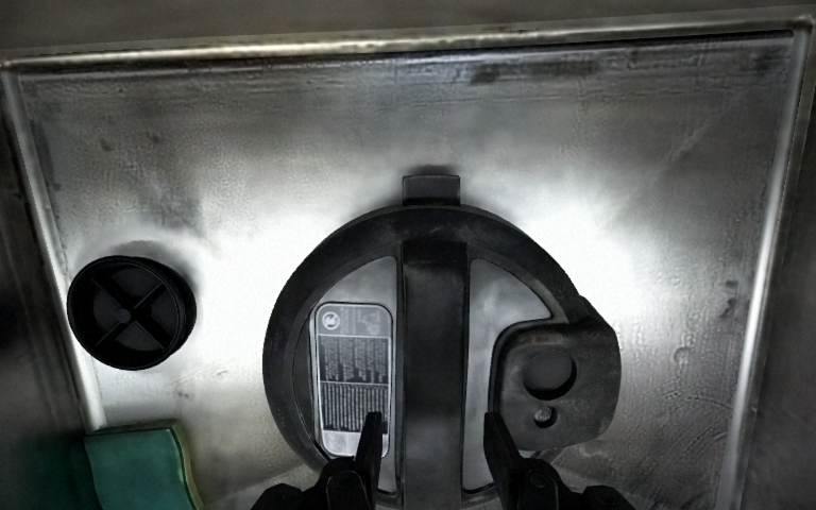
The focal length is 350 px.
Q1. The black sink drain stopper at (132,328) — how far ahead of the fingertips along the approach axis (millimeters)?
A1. 92 mm

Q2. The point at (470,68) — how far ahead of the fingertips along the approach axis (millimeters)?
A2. 90 mm

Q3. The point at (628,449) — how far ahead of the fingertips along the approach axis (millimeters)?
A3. 102 mm

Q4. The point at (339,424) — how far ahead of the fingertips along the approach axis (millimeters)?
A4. 53 mm

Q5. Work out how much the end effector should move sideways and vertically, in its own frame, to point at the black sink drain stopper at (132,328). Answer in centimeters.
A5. left by 21.5 cm, then up by 1.2 cm

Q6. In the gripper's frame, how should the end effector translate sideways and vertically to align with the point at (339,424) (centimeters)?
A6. left by 5.6 cm, then down by 3.8 cm

